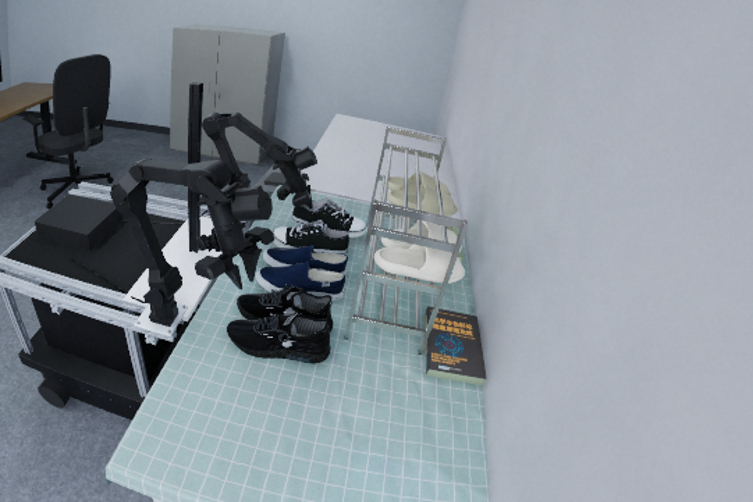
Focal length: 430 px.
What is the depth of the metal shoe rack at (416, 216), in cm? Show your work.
Actual size ≈ 21.6 cm
Opposite edges: (367, 232), (459, 251)
Size in pixels = √((459 - 367)² + (251 - 232)²) = 94 px
Depth = focal length × actual size / size in pixels = 430 × 21.6 / 94 = 98.8 cm
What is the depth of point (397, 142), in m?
2.64
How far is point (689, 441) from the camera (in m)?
0.31
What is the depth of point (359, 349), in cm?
111.8
